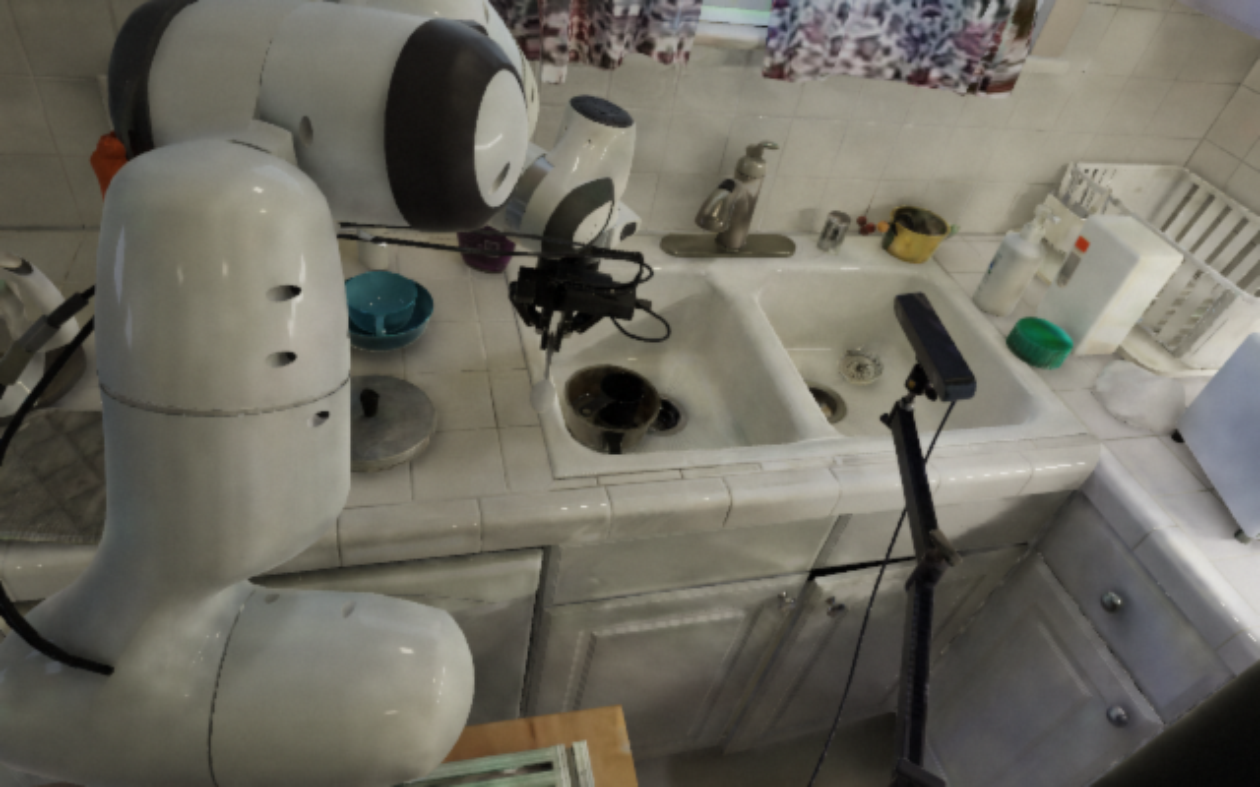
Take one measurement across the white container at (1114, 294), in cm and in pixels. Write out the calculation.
Actual size ≈ 15.3 cm
Edge pixels: (1065, 258), (1141, 314)
Apparent size = sqrt((1141 - 1065)^2 + (314 - 258)^2) = 94 px
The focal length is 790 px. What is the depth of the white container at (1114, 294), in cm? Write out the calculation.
Distance = focal length * actual size / apparent size = 790 * 15.3 / 94 = 128.6 cm
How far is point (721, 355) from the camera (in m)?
1.425
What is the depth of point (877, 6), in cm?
123.5
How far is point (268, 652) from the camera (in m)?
0.420
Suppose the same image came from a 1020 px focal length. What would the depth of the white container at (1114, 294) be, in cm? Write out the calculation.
Distance = focal length * actual size / apparent size = 1020 * 15.3 / 94 = 166.0 cm
